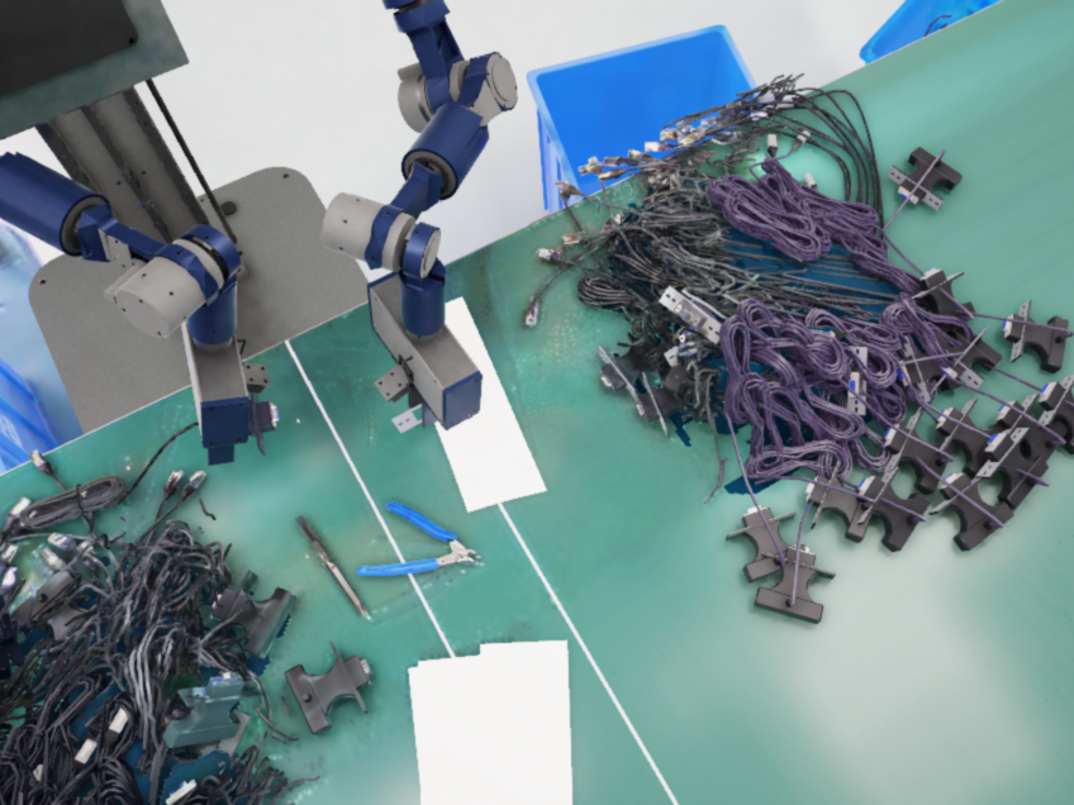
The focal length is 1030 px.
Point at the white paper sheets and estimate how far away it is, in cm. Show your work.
Pixel: (448, 744)
Edge pixels: (415, 742), (506, 730)
Size in the image = √((506 − 415)² + (742 − 730)²) = 92 px
Real size ≈ 9.7 cm
Distance = focal length × real size ÷ size in the image = 1030 × 9.7 ÷ 92 = 108.6 cm
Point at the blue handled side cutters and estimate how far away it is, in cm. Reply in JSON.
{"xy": [456, 556], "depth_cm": 117.0}
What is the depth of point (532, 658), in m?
1.126
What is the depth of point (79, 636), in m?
1.077
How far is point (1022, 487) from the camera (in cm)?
120.0
